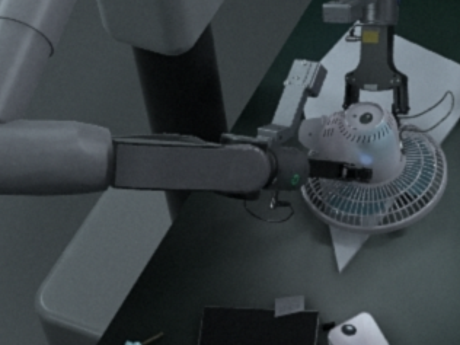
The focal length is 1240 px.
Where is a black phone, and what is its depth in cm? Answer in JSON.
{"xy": [267, 338], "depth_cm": 166.4}
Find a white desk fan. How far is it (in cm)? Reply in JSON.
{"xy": [341, 137], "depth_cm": 173.7}
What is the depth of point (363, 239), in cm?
176.8
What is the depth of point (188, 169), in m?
1.46
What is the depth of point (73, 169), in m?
1.42
